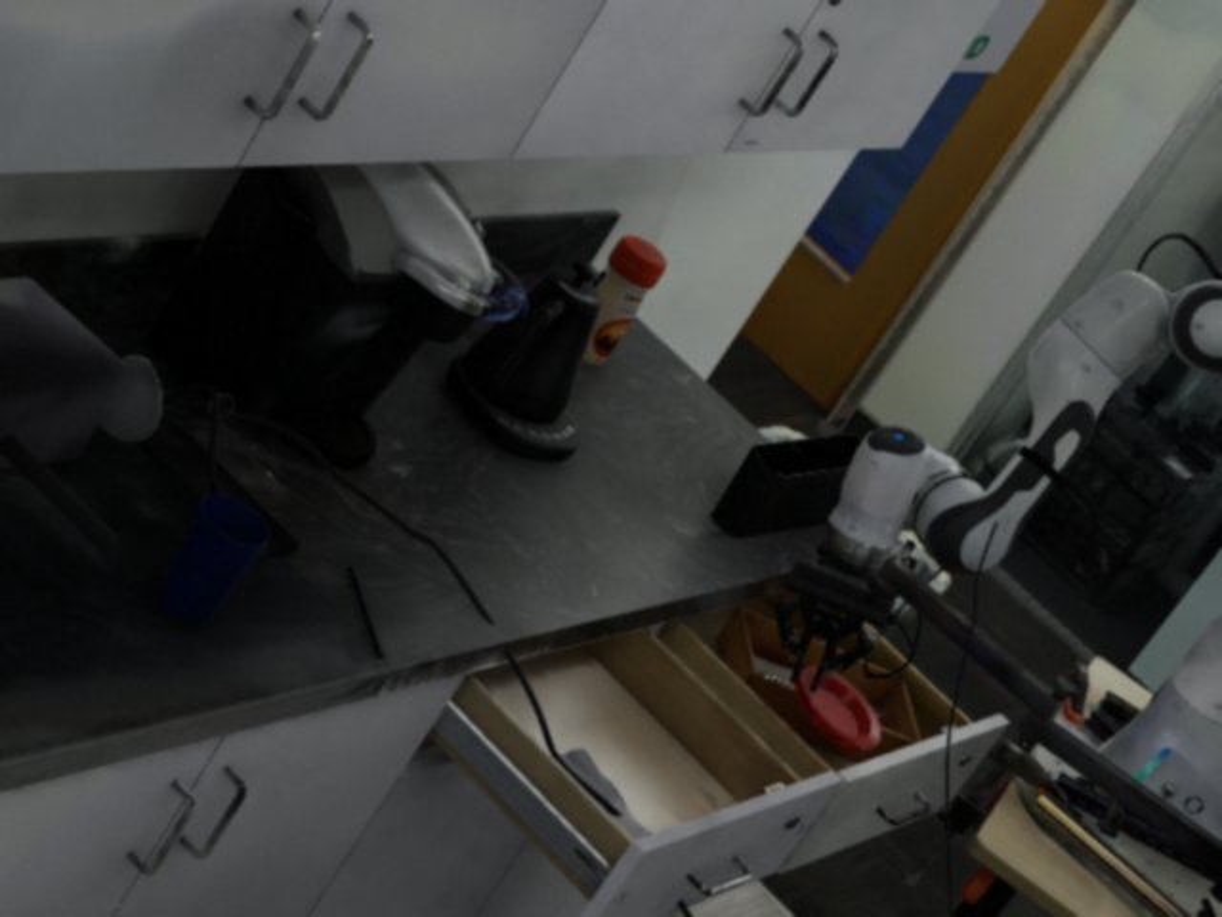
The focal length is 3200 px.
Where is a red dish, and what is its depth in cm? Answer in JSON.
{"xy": [850, 721], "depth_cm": 401.9}
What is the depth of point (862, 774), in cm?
389.4
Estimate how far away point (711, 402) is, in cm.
441.4
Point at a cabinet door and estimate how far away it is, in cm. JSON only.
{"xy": [709, 86], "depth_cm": 370.5}
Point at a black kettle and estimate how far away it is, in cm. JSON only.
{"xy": [537, 352], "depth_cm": 395.4}
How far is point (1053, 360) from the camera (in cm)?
385.6
